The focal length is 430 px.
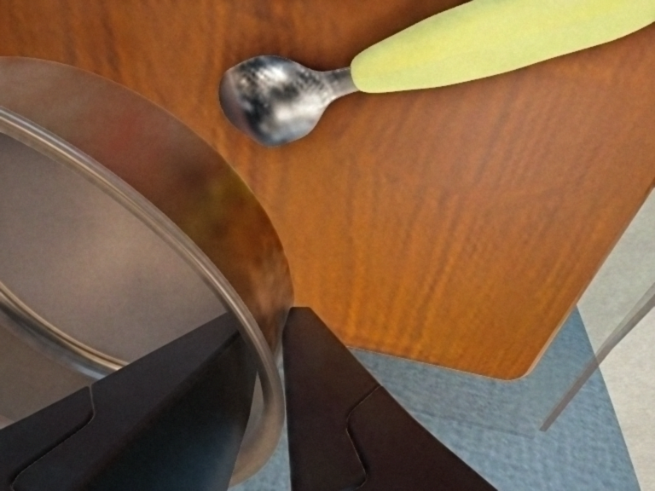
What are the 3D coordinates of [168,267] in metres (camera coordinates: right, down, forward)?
(-0.035, 0.005, 0.095)

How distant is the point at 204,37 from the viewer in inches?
5.89

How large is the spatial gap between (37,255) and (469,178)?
14.0 centimetres

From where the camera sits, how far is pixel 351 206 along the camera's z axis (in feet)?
0.587

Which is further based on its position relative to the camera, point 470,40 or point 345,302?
point 345,302

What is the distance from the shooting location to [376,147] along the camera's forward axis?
16.2 cm

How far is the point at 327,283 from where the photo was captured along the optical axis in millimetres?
206

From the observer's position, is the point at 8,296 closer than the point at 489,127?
Yes

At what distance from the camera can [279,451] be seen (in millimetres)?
260

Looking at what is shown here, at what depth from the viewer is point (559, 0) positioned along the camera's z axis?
0.364 ft

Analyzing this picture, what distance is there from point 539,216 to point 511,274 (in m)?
0.030

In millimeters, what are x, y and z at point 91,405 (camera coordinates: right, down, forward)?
(-24, 16, 43)

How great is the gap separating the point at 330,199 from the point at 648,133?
113 mm

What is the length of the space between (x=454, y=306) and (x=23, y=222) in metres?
0.168

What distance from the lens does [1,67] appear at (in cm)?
6.2

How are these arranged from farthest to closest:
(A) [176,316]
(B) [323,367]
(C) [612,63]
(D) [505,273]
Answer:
(D) [505,273], (C) [612,63], (A) [176,316], (B) [323,367]

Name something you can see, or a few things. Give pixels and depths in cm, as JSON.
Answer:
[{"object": "yellow-green handled scoop", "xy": [290, 106], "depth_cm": 14.4}]

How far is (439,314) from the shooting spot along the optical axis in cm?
20.5
